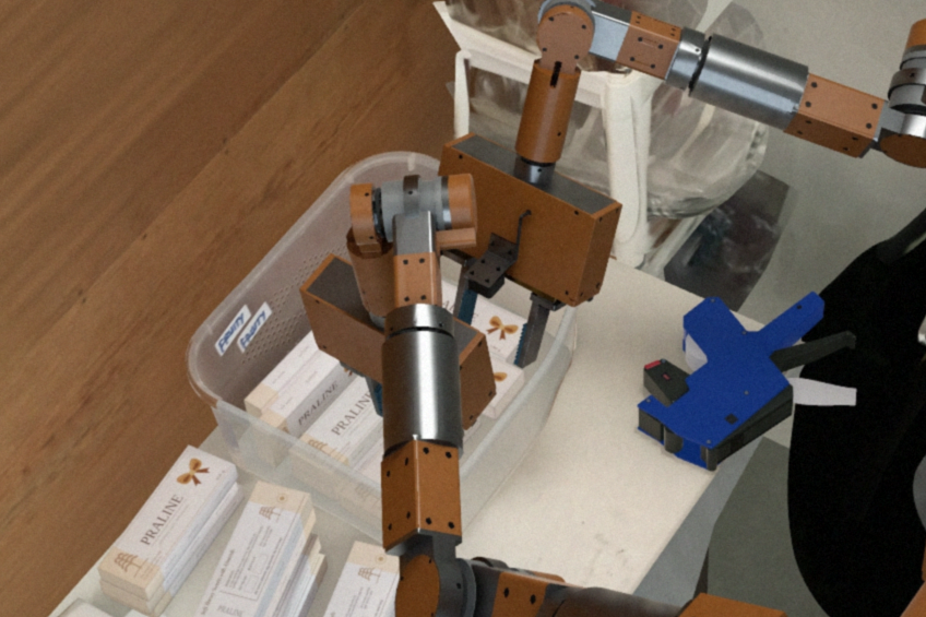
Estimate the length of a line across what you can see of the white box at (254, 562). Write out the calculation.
Actual size ~ 5.6 cm
Edge pixels: (224, 549), (282, 575)
Size in pixels = sqrt((282 - 224)**2 + (575 - 549)**2) = 64 px
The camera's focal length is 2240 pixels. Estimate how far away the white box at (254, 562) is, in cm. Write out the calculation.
Depth = focal length * actual size / size in pixels = 2240 * 5.6 / 64 = 196.0 cm
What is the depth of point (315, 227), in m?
2.165
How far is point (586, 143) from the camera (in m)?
2.273
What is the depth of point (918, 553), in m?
2.435
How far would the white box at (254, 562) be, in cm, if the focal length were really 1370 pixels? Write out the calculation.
Depth = focal length * actual size / size in pixels = 1370 * 5.6 / 64 = 119.9 cm
